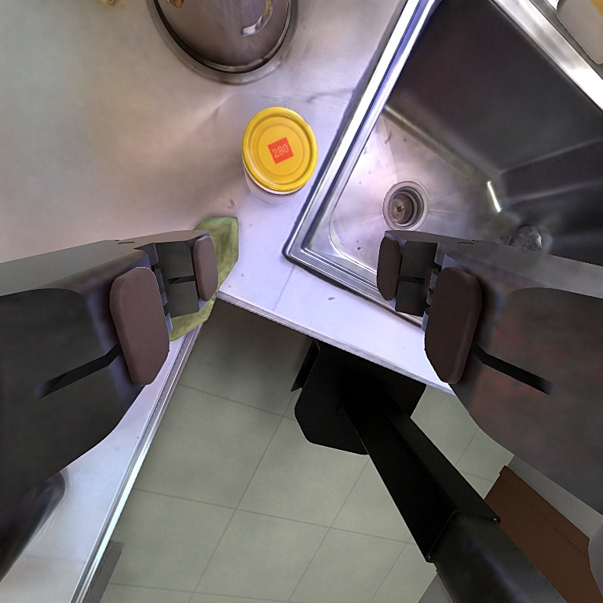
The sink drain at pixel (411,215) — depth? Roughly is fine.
0.59 metres.
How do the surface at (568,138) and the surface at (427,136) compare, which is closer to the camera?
The surface at (568,138).
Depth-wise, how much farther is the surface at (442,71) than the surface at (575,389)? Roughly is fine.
0.36 metres.
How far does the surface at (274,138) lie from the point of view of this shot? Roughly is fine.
0.21 metres.
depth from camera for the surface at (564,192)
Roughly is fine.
0.47 metres.
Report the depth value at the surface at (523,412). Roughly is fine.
0.05 metres.
